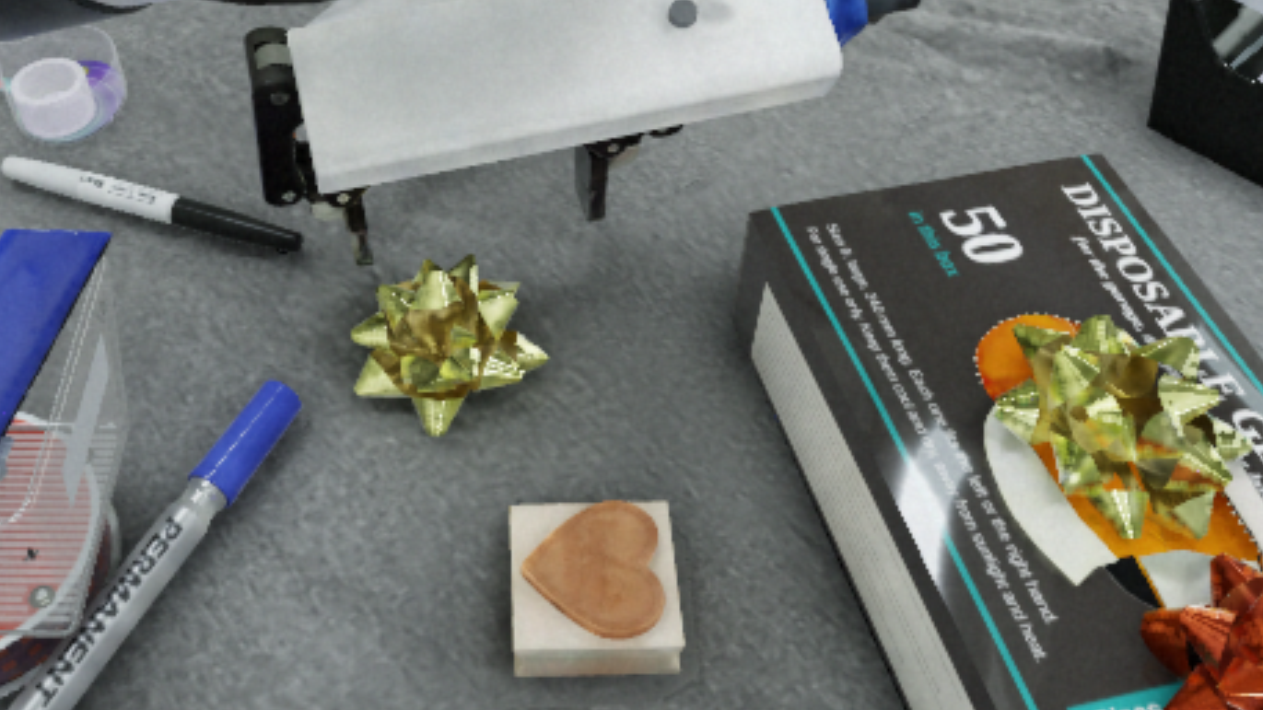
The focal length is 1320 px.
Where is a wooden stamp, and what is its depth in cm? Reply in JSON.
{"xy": [625, 606], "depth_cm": 39.4}
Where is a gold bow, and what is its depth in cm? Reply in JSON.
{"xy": [438, 366], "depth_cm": 47.6}
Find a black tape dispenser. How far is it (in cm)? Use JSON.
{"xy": [1231, 98], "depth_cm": 51.4}
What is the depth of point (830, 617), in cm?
41.3
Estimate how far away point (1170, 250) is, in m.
0.434
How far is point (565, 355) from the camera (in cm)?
48.7
